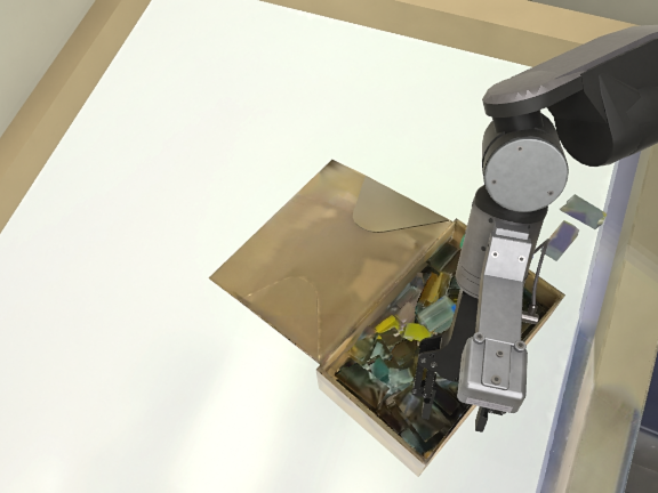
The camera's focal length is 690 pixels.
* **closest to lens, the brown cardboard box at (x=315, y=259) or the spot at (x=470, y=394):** the spot at (x=470, y=394)
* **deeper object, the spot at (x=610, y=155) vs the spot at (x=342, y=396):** the spot at (x=342, y=396)
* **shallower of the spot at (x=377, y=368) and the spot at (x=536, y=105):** the spot at (x=536, y=105)
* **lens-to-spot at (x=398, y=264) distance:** 778 mm
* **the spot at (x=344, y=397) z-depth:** 723 mm
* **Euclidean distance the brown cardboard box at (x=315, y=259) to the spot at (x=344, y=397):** 169 mm
